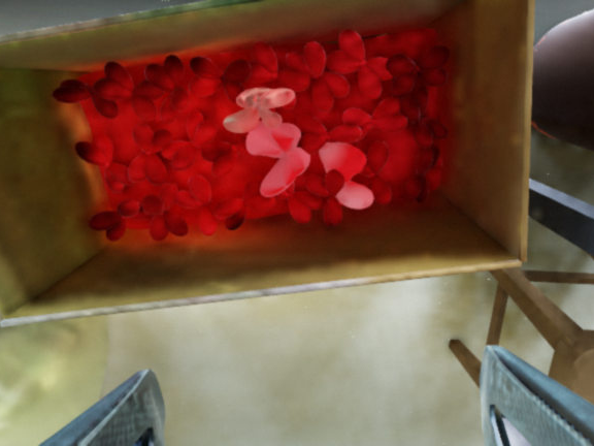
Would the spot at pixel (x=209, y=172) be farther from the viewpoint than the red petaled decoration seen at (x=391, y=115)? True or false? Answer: True
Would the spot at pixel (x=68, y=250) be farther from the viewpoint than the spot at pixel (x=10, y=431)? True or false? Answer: False
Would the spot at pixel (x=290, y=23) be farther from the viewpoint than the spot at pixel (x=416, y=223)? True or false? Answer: False
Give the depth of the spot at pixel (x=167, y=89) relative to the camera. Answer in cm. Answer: 68.8 cm
